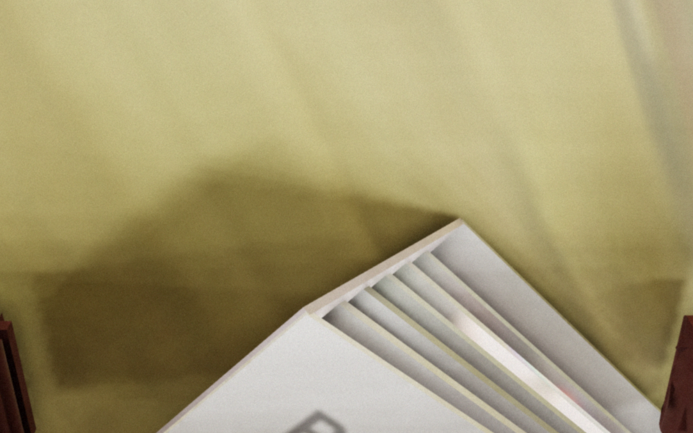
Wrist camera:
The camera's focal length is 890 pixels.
What's the camera's distance to point (307, 407)? (Unit: m) -> 0.093
which one is more distant point (310, 377) or point (538, 350) -> point (538, 350)
What's the camera-distance offset of point (21, 410) beyond point (384, 339)? (Unit: m) -> 0.027
How far away from the viewer does point (455, 257) sit? (Unit: m) -> 0.128
What depth does the camera see point (520, 412) at? (Unit: m) -> 0.116
